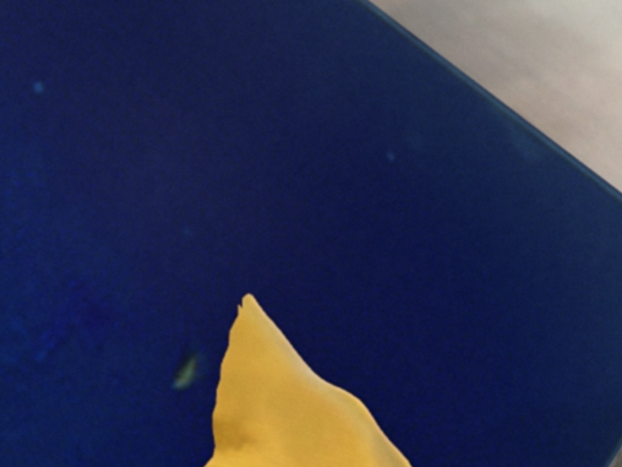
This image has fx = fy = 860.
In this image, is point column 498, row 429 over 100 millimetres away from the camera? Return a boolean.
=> true
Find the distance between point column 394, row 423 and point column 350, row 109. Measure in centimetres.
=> 10.5 centimetres
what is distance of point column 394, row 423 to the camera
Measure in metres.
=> 0.233 metres
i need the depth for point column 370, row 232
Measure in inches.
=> 10.3 inches
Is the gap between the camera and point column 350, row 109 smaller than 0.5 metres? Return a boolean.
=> true
